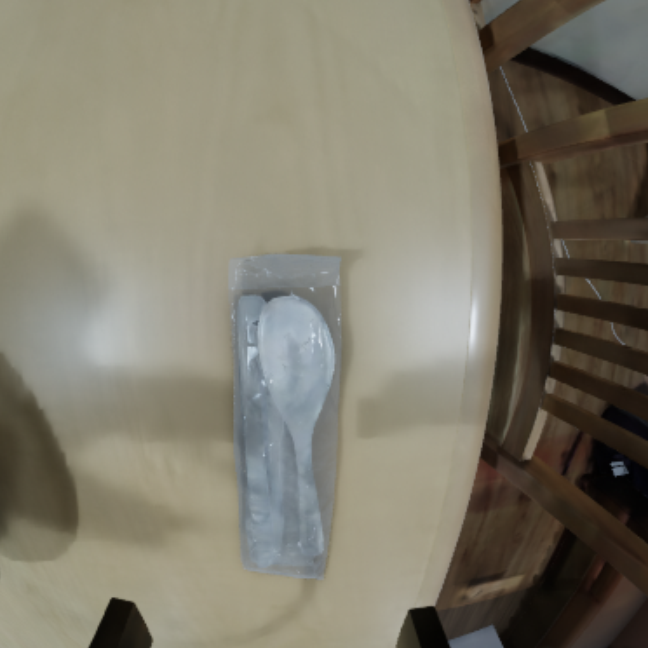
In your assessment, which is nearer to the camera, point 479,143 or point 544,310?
point 479,143

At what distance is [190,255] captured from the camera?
0.154 m

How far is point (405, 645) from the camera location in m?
0.063

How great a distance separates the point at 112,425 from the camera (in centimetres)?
16.3

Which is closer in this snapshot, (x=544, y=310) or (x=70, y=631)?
(x=70, y=631)

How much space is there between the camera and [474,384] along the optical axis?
17.6 cm

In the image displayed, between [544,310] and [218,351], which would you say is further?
[544,310]

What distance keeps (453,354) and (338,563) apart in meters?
0.148

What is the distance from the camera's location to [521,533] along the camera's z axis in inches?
45.42

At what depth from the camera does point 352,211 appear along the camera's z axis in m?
0.157

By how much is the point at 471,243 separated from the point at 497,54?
1.180 ft

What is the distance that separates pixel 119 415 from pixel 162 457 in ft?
0.109

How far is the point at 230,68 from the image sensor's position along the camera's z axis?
0.141 metres

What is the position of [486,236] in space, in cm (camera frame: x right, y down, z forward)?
(8.2, -4.6, 16.4)

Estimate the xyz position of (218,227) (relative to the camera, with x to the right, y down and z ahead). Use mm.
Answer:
(-47, -45, 153)

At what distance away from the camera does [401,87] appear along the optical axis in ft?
0.488

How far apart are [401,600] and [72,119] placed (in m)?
0.374

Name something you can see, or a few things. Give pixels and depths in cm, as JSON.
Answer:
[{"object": "plastic cutlery", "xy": [276, 469], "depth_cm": 16.2}, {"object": "chair", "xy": [526, 316], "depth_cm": 45.2}]
